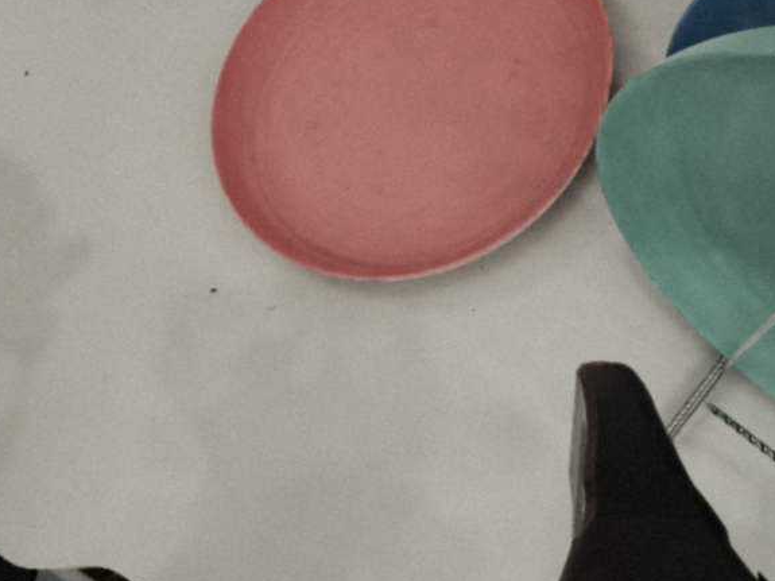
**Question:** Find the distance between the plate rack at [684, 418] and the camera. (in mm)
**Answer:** Roughly 326 mm

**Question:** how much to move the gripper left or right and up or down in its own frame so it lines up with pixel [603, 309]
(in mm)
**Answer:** Right by 44 mm, down by 94 mm

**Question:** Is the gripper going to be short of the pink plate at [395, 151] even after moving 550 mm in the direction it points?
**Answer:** No

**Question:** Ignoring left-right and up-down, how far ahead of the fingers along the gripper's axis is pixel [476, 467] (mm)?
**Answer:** Roughly 189 mm

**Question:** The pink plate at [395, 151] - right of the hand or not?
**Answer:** No

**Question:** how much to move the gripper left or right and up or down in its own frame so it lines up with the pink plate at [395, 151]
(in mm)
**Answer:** Left by 44 mm, down by 47 mm

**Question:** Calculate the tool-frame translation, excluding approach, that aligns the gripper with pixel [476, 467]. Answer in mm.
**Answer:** Left by 12 mm, down by 152 mm

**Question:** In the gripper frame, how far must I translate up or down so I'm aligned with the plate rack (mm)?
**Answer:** Down by 120 mm

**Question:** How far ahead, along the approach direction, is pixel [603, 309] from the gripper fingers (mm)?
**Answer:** Roughly 218 mm

